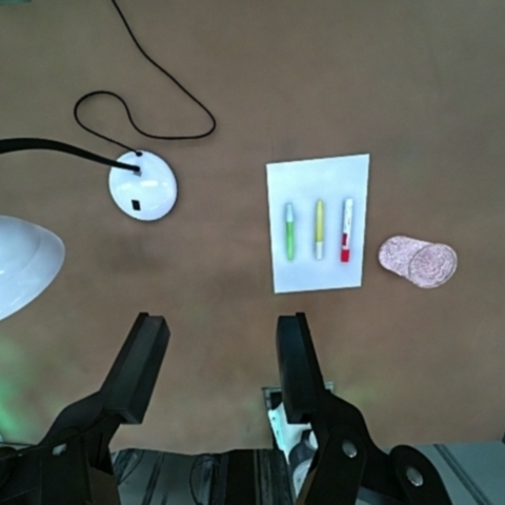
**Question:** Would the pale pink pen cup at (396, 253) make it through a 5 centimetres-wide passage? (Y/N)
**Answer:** N

